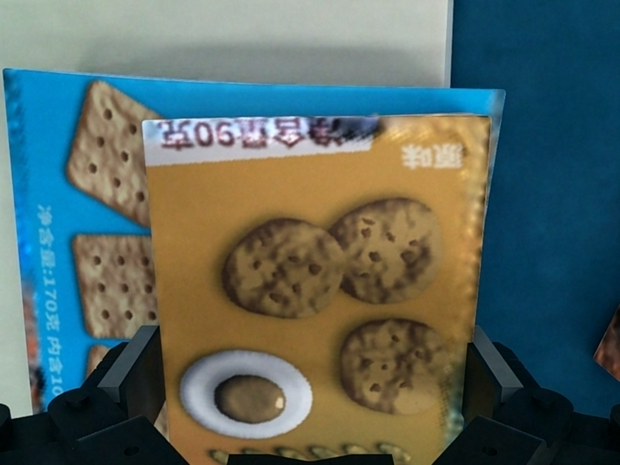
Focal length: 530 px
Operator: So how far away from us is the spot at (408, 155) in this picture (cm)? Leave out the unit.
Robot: 13.1
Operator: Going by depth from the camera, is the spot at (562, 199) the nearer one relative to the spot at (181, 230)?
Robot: no
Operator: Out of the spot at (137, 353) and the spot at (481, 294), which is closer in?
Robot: spot at (137, 353)
